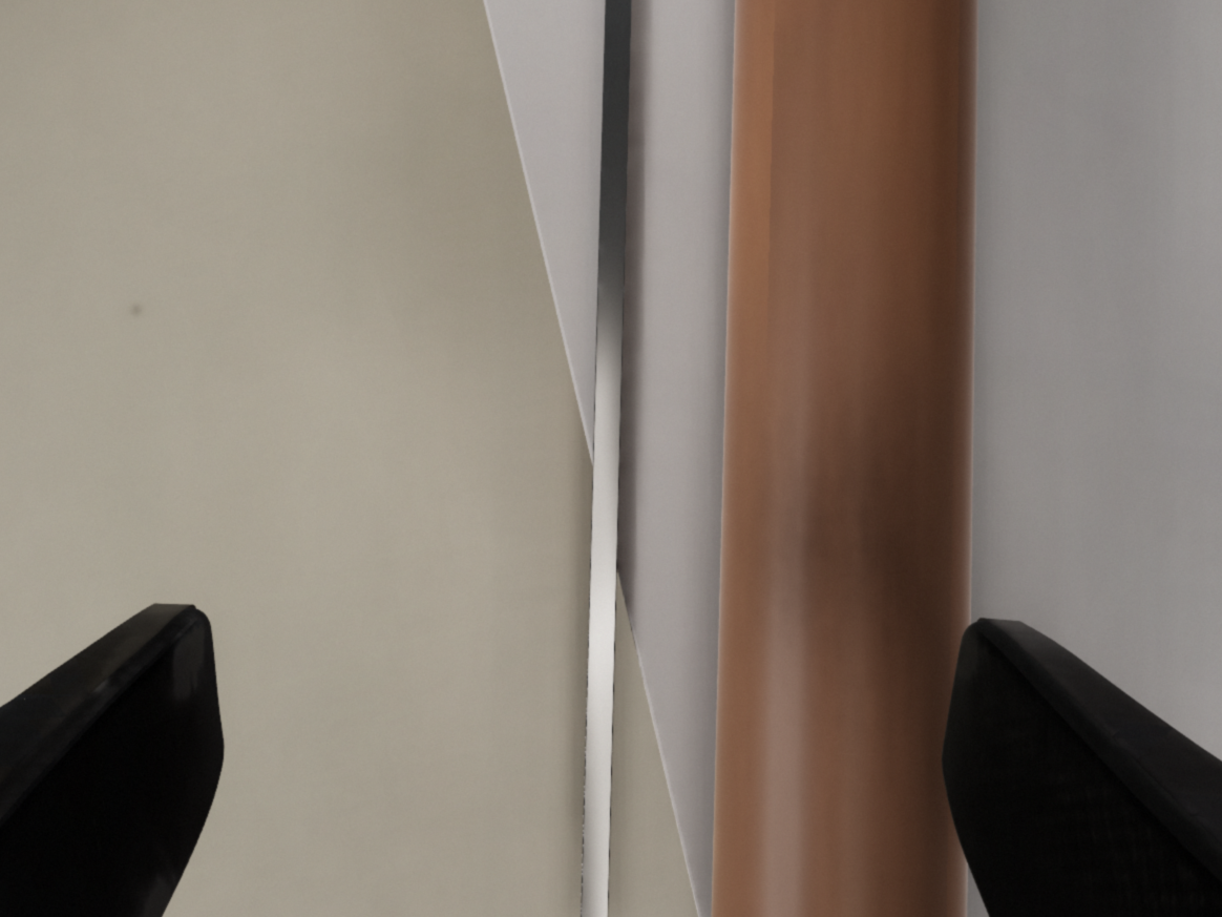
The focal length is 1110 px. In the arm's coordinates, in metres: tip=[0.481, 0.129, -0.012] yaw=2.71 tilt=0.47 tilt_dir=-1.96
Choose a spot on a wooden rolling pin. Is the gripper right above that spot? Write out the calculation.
Wooden rolling pin: at (875, 671)
Going straight down, the gripper lands at: (596, 613)
Gap right in the image ≈ 0.041 m
Gap up in the image ≈ -0.004 m
Image right, in the arm's axes = (cos(yaw), sin(yaw)) = (cos(2.71), sin(2.71)) = (-0.908, 0.418)
Image up, in the arm's axes = (-sin(yaw), cos(yaw)) = (-0.418, -0.908)
Move = gap right × image right + gap up × image up = 0.041 × (-0.908, 0.418) + (-0.004) × (-0.418, -0.908) = (-0.036, 0.021) m
New position = tip + move = (0.481, 0.129) + (-0.036, 0.021) = (0.445, 0.150) m
Length of the move = √((-0.036)² + 0.021²) = 0.042 m
Lined up (within 0.02 m)? 0.042 ≥ 0.02, so no
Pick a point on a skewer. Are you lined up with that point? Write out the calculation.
Skewer: at (608, 312)
Going straight down, the gripper lands at: (596, 613)
Gap right in the image ≈ 0.001 m
Gap up in the image ≈ 0.055 m
Image right, in the arm's axes = (cos(yaw), sin(yaw)) = (cos(2.71), sin(2.71)) = (-0.908, 0.418)
Image up, in the arm's axes = (-sin(yaw), cos(yaw)) = (-0.418, -0.908)
Move = gap right × image right + gap up × image up = 0.001 × (-0.908, 0.418) + 0.055 × (-0.418, -0.908) = (-0.024, -0.050) m
New position = tip + move = (0.481, 0.129) + (-0.024, -0.050) = (0.457, 0.079) m
Length of the move = √((-0.024)² + (-0.050)²) = 0.055 m
Lined up (within 0.02 m)? 0.055 ≥ 0.02, so no
